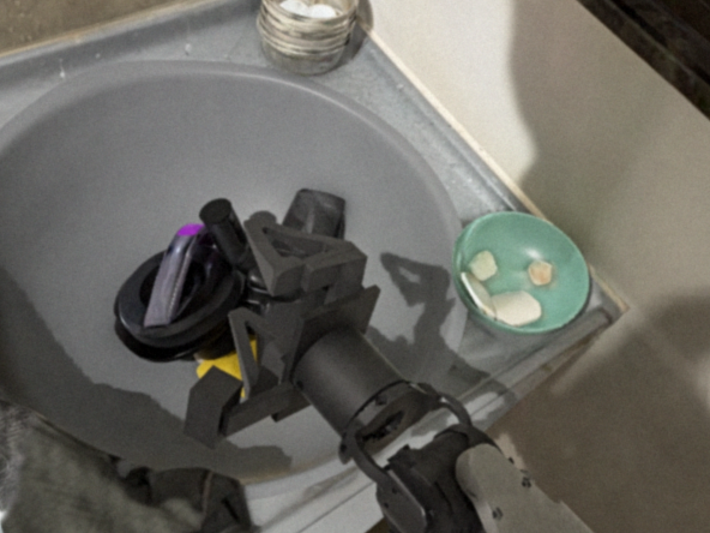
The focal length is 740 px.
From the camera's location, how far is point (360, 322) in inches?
19.93

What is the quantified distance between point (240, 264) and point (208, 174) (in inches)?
6.32

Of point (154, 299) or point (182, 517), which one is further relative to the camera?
point (154, 299)

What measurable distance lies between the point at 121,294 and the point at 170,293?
8.2 centimetres

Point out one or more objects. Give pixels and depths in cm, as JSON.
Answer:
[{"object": "ribbed round container", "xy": [274, 28], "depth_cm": 83.9}, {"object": "mint green bowl", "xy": [570, 280], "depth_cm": 75.5}, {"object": "black vacuum cleaner component", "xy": [194, 280], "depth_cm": 86.9}]

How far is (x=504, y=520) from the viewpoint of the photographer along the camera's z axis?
402 mm

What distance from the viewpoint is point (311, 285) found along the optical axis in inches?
18.82

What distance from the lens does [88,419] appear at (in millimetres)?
766

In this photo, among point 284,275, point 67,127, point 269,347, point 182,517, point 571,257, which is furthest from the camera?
point 67,127

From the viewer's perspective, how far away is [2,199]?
779mm

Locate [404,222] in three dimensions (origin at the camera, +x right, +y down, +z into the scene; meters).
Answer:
(0.059, -0.051, 0.875)

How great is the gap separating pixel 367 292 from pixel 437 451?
0.114 meters

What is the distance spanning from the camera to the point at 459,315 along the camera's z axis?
747 mm

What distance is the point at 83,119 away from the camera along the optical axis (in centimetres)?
83.9

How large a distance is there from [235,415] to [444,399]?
0.445ft

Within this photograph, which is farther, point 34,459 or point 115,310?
point 115,310

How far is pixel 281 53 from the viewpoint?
0.856 meters

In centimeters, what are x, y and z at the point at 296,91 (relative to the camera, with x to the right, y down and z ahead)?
(-6.8, -20.5, 88.5)
